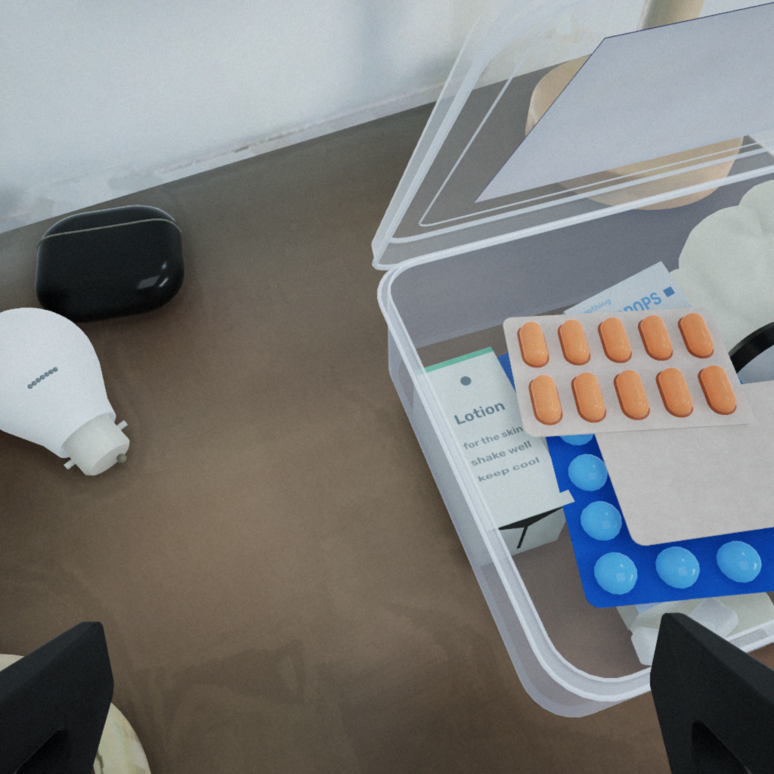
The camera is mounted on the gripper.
camera image wise should i go up or down to be aiming at the black earbud case near column 137, row 239
[a] up [b] down
Answer: a
Which way to the pill strip near column 695, row 473 from the tool tip, left or right?
[a] right [b] left
Answer: a
Which is closest to the gripper fingers — the white light bulb near column 35, row 342 or the surface at column 696, row 494?
[a] the surface at column 696, row 494 [b] the white light bulb near column 35, row 342
Answer: a
Align with the black earbud case near column 137, row 239: left or right?
[a] right [b] left
Answer: b
Along the gripper's forward direction, how far do the fingertips have left to the surface at column 771, row 309?
[a] 61 mm [b] 102 mm [c] 282 mm [d] 169 mm
Answer: d
How far apart are the fingertips and the surface at column 148, row 220?
[a] 411 mm [b] 248 mm
Answer: b
What left-right shift would put the TCP in line with the surface at column 771, row 309?
[a] 140 mm to the right [b] 140 mm to the left
Answer: a
